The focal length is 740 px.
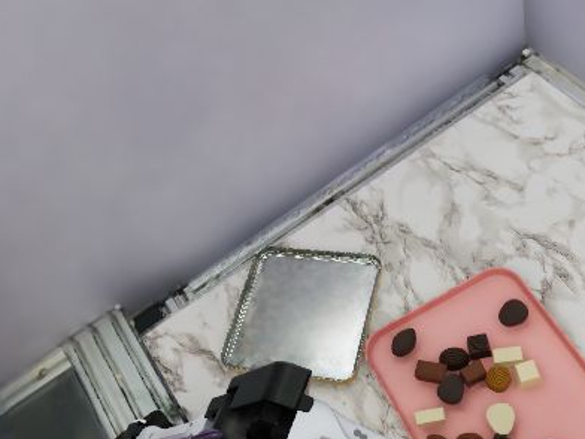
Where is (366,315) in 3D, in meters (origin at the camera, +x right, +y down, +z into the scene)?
(0.097, 0.125, 0.954)

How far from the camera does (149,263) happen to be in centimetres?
105.7

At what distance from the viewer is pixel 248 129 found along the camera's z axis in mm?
1005

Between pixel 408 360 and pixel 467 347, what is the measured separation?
75 mm

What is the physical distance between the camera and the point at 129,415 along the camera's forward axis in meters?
0.973

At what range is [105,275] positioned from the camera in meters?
1.027

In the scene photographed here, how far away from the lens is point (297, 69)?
98.4 centimetres

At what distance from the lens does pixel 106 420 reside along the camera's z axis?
978 millimetres

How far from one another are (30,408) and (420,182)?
610 millimetres

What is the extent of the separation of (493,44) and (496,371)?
21.53 inches

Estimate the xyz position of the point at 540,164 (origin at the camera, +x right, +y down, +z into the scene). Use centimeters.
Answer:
(35.1, -7.7, 101.4)

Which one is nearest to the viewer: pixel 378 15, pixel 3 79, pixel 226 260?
pixel 3 79

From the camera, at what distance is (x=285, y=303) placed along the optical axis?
3.282ft

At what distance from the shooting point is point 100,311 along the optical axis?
105.8 centimetres

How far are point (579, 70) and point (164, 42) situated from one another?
0.614 m

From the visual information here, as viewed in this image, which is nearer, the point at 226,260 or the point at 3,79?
the point at 3,79

